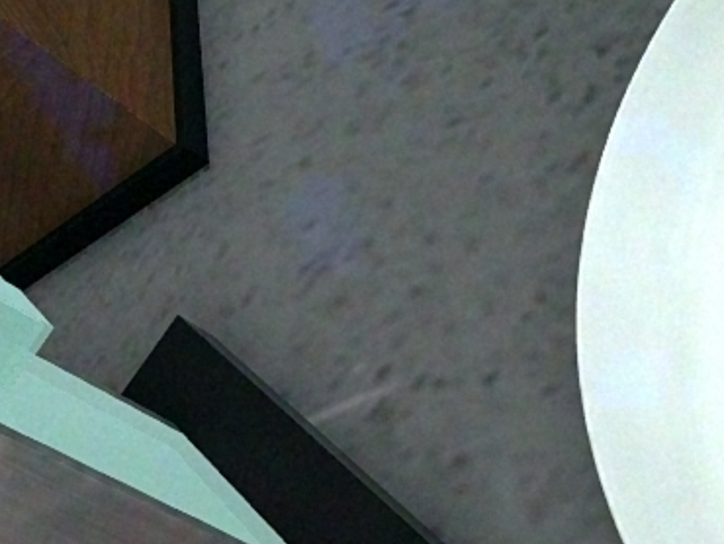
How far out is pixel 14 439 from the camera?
0.186m

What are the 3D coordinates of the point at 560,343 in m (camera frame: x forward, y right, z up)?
(0.242, 0.034, -0.012)

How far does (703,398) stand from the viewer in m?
0.213

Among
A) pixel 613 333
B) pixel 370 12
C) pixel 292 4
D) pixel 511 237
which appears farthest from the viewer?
pixel 292 4

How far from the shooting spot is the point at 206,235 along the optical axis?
1.058ft

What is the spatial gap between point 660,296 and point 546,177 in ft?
0.157

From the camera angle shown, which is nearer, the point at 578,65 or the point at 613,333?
the point at 613,333

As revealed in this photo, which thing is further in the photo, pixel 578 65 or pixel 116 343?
pixel 116 343

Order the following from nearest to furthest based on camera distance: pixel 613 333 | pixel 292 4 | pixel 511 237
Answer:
pixel 613 333, pixel 511 237, pixel 292 4

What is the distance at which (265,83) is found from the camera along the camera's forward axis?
13.23 inches

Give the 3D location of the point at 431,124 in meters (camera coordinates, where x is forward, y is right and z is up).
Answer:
(0.290, 0.015, 0.031)

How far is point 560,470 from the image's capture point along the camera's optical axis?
23.0 centimetres

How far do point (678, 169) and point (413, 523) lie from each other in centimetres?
7.4

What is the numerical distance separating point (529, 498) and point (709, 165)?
6.3 cm

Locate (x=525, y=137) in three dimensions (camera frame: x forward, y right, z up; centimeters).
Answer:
(27.0, 3.2, 2.6)

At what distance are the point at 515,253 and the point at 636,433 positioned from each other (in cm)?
6.0

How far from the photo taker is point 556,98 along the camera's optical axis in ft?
0.885

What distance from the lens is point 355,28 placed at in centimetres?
32.3

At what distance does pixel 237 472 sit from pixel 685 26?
4.49 inches

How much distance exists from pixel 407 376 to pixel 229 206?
3.18 inches

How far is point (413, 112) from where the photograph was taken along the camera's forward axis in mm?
295

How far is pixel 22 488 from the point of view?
0.190 m

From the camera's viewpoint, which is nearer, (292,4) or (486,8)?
(486,8)
